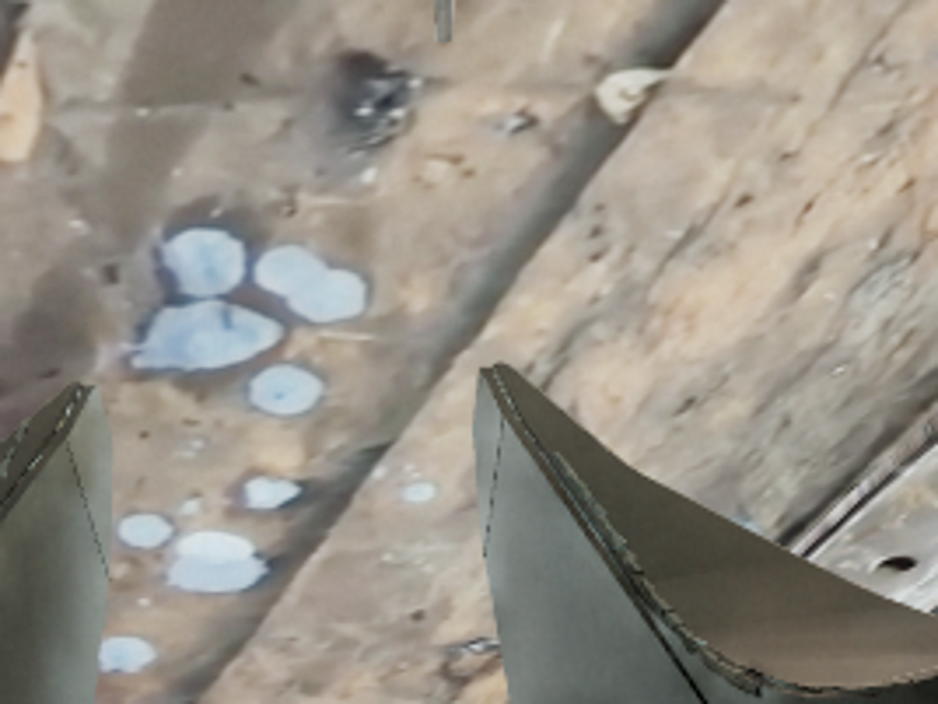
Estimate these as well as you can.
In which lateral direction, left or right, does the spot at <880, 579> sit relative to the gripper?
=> Right.
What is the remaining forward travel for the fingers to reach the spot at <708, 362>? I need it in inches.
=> 1.8 in.
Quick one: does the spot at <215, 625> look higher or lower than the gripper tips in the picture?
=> Lower.
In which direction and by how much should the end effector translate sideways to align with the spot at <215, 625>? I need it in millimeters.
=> Left 13 mm.
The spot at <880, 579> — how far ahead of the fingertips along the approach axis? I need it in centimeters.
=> 3.8 cm.
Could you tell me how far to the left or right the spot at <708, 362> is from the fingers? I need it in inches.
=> Right 2.5 in.
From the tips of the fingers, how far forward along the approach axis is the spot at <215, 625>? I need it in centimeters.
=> 3.9 cm.
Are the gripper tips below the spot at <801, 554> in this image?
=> No.
